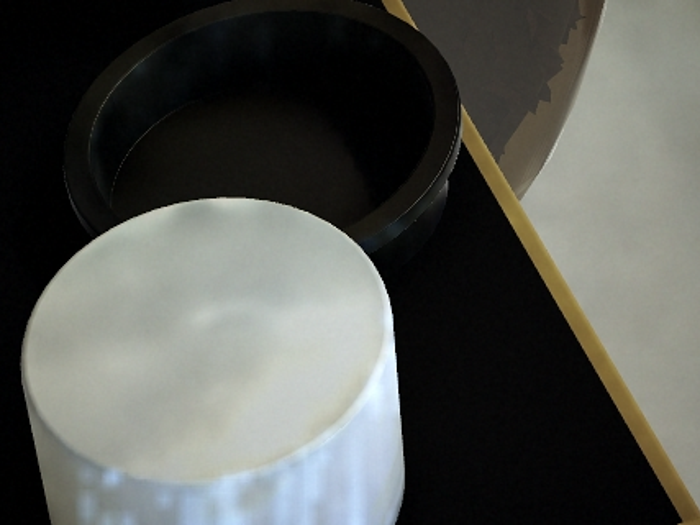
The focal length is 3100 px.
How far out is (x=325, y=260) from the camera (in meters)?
0.50

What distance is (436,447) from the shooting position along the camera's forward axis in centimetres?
52.2

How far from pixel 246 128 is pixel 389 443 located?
0.335 ft

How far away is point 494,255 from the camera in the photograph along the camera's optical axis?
553 mm

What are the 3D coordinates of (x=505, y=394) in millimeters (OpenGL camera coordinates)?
(27, -23, -529)

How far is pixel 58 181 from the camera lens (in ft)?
1.90

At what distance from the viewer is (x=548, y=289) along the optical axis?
1.791ft

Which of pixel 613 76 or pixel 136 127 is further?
pixel 613 76

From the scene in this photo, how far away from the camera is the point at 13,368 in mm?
545

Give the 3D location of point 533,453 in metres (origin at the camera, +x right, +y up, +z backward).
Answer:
(0.031, -0.032, -0.519)

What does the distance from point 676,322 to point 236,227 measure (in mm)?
313

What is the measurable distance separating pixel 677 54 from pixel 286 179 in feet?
1.07

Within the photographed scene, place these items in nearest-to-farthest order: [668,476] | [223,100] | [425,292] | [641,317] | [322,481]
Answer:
1. [322,481]
2. [668,476]
3. [425,292]
4. [223,100]
5. [641,317]

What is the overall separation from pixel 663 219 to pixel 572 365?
0.991ft

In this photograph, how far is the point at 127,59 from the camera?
576 mm

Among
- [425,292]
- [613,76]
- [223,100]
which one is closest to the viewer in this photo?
[425,292]

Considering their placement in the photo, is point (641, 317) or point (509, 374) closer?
point (509, 374)

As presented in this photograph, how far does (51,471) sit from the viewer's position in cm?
49.3

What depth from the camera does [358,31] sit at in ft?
1.88

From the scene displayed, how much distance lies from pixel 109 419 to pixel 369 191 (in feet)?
0.32

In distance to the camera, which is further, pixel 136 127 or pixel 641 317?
pixel 641 317

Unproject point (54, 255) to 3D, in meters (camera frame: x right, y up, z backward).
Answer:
(-0.054, 0.001, -0.564)

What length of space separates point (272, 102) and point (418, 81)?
0.110 feet
